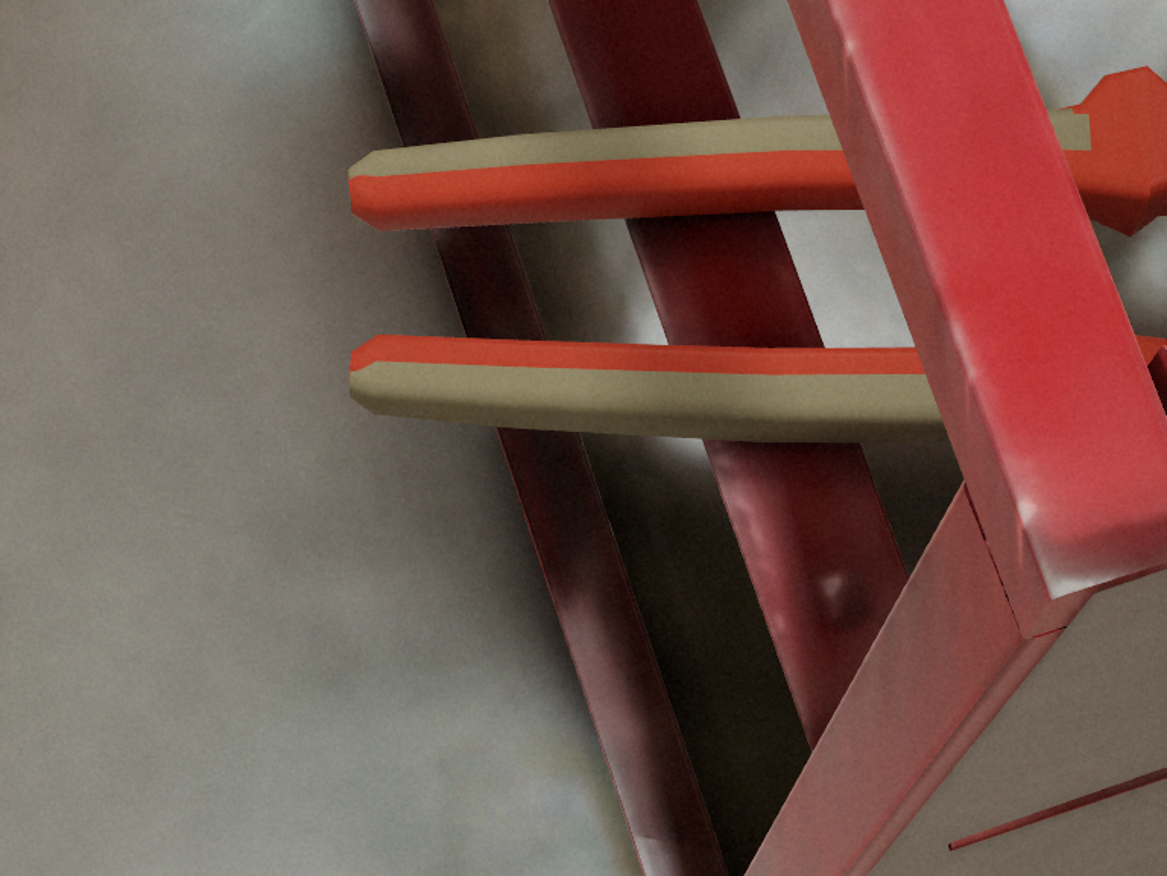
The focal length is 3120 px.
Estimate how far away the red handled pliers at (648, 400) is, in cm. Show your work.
Physical span ≈ 2.0 cm
Edges: (648, 436), (650, 343)
Span in the image = √((650 − 648)² + (436 − 343)²) = 93 px
Depth = focal length × physical span / span in the image = 3120 × 2.0 / 93 = 67.1 cm
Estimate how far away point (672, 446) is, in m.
1.027
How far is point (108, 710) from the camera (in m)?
0.998
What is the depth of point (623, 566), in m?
0.999
